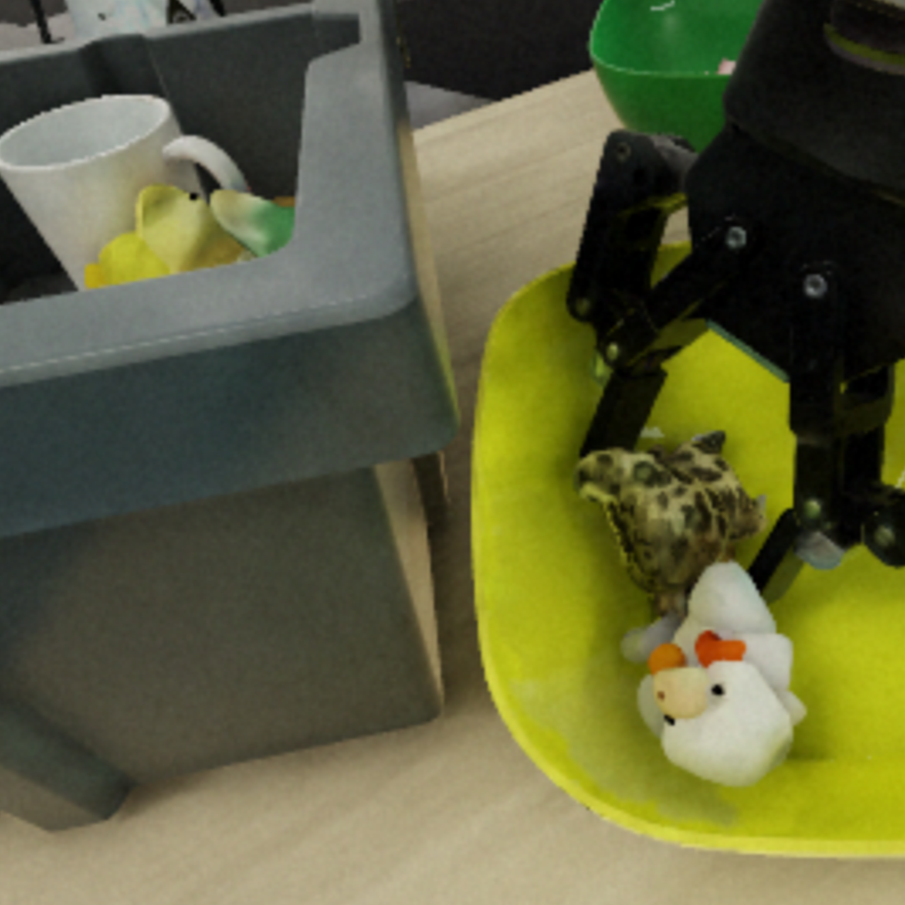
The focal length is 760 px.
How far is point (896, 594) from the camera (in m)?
0.249
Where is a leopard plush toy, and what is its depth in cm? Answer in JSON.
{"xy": [693, 489], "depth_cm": 23.4}
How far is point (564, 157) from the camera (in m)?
0.505
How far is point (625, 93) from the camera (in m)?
0.390
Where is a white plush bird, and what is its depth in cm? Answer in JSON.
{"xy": [716, 686], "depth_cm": 18.6}
